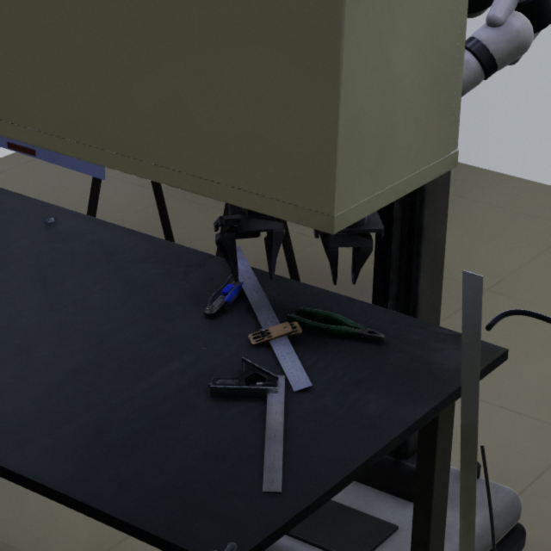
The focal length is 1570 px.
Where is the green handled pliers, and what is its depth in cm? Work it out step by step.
Position in the image: (346, 325)
Opposite edges: (289, 314), (384, 337)
Apparent span = √((384 − 289)² + (337 − 314)²) = 98 px
True span ≈ 16.0 cm
Depth = focal length × true span ÷ apparent span = 1570 × 16.0 ÷ 98 = 256.3 cm
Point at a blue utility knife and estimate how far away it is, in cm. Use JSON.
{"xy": [219, 306], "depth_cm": 248.3}
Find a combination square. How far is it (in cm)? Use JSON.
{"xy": [273, 443], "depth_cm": 211.4}
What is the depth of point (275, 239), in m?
2.477
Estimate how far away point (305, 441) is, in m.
2.132
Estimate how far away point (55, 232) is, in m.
2.771
